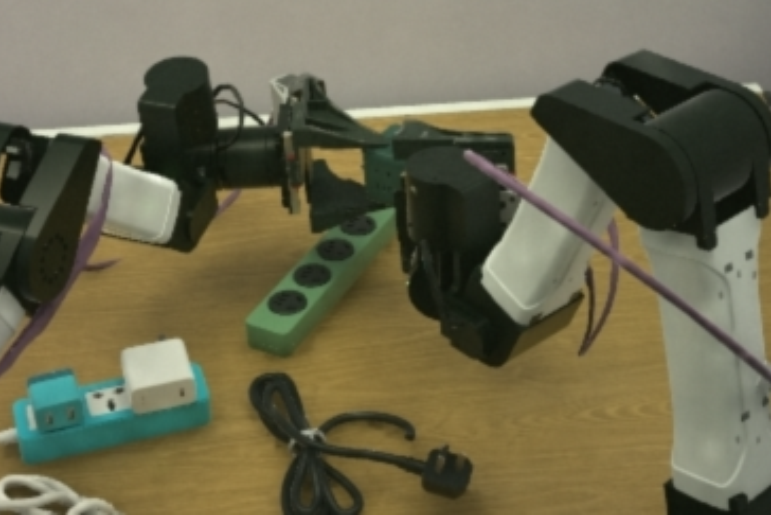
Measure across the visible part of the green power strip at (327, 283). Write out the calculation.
Real span ≈ 5.2 cm
Edge pixels: (300, 260), (342, 296)
Apparent span = √((342 - 300)² + (296 - 260)²) = 55 px
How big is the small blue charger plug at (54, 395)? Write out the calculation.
Real span ≈ 4.6 cm
Edge pixels: (49, 373), (62, 427)
Apparent span = √((62 - 49)² + (427 - 373)²) = 56 px
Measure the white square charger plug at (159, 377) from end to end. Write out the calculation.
Real span ≈ 5.8 cm
Edge pixels: (150, 343), (167, 408)
Apparent span = √((167 - 150)² + (408 - 343)²) = 67 px
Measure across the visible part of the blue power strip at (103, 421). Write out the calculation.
Real span ≈ 5.5 cm
Edge pixels: (95, 383), (109, 446)
Apparent span = √((109 - 95)² + (446 - 383)²) = 65 px
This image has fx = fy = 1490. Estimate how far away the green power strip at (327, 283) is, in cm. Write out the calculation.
Distance = focal length · real span / apparent span = 1490 · 5.2 / 55 = 140.9 cm
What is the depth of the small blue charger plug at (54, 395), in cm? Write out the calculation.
Distance = focal length · real span / apparent span = 1490 · 4.6 / 56 = 122.4 cm
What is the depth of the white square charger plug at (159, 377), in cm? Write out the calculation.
Distance = focal length · real span / apparent span = 1490 · 5.8 / 67 = 129.0 cm
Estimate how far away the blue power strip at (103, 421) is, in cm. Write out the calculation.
Distance = focal length · real span / apparent span = 1490 · 5.5 / 65 = 126.1 cm
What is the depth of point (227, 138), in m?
1.33
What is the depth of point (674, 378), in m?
0.95
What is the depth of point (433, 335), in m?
1.34
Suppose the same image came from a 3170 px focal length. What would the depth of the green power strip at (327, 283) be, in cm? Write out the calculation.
Distance = focal length · real span / apparent span = 3170 · 5.2 / 55 = 299.7 cm
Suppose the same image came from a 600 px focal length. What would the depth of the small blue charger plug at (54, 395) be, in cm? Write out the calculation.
Distance = focal length · real span / apparent span = 600 · 4.6 / 56 = 49.3 cm
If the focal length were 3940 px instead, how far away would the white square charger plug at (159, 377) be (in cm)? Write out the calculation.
Distance = focal length · real span / apparent span = 3940 · 5.8 / 67 = 341.1 cm
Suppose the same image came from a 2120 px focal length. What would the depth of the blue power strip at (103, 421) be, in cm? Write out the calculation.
Distance = focal length · real span / apparent span = 2120 · 5.5 / 65 = 179.4 cm
